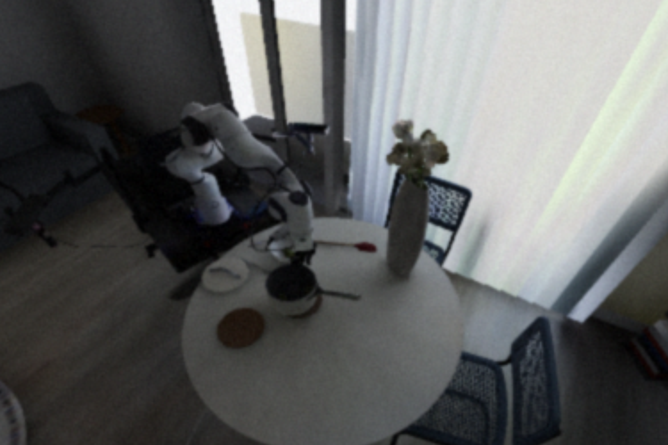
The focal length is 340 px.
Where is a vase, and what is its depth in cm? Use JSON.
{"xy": [412, 210], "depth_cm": 126.2}
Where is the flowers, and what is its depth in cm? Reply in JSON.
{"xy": [431, 148], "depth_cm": 106.1}
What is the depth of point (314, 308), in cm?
138.9
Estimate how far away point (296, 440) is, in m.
1.059
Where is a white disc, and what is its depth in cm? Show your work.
Position in the image: (212, 280)
Opposite edges: (203, 275), (247, 275)
Apparent size = 247 - 203 = 44 px
Actual size ≈ 19.3 cm
Distance = focal length · actual size / apparent size = 340 · 19.3 / 44 = 149.1 cm
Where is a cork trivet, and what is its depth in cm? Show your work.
Position in the image: (241, 330)
Opposite edges: (217, 328), (263, 328)
Apparent size = 263 - 217 = 46 px
Actual size ≈ 17.8 cm
Distance = focal length · actual size / apparent size = 340 · 17.8 / 46 = 131.6 cm
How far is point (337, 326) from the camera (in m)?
1.344
